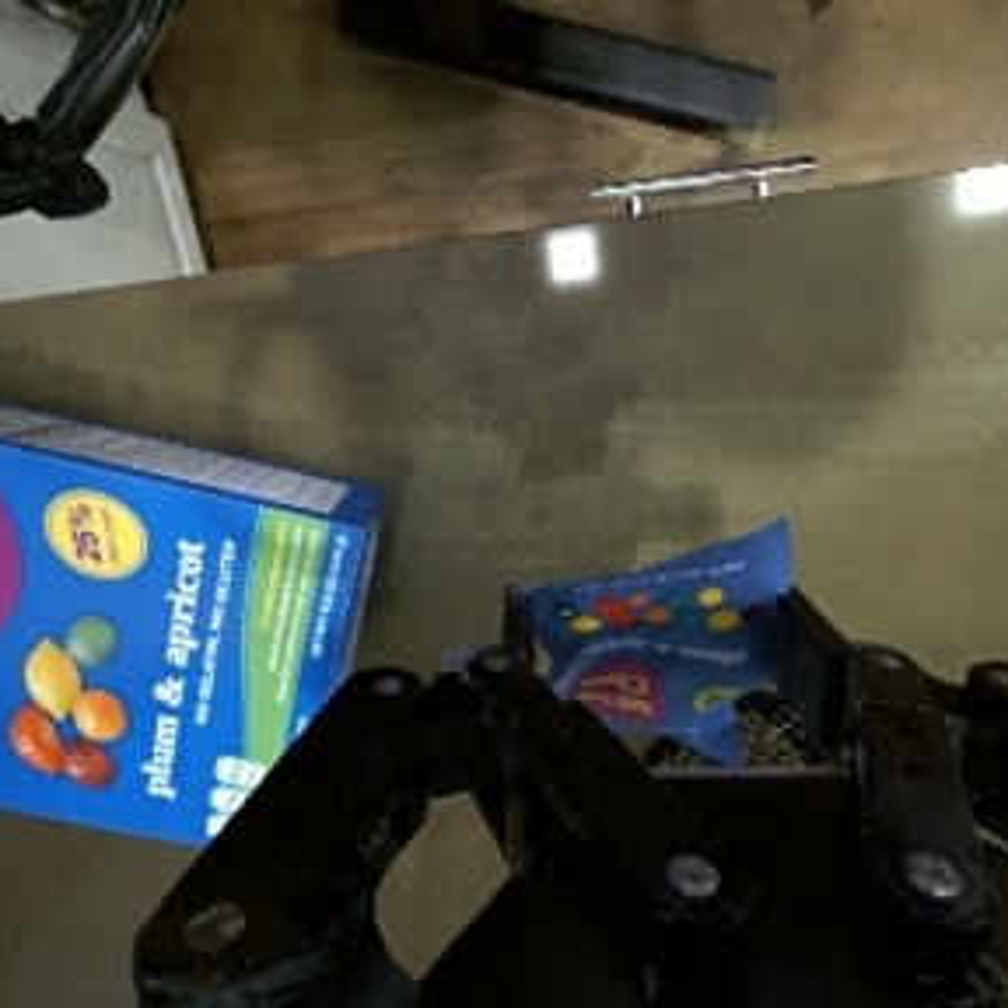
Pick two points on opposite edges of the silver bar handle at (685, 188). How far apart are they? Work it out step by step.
True span ≈ 13.2 cm
Edge pixels: (591, 201), (815, 172)
Apparent span = √((815 - 591)² + (201 - 172)²) = 226 px
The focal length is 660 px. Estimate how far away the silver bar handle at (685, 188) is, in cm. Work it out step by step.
Distance from the camera = focal length × true span / apparent span = 660 × 13.2 / 226 = 38.5 cm
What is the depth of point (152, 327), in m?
0.287
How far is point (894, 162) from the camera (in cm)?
111.9
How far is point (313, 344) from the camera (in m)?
0.292
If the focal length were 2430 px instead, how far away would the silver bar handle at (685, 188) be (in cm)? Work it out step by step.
Distance from the camera = focal length × true span / apparent span = 2430 × 13.2 / 226 = 141.9 cm
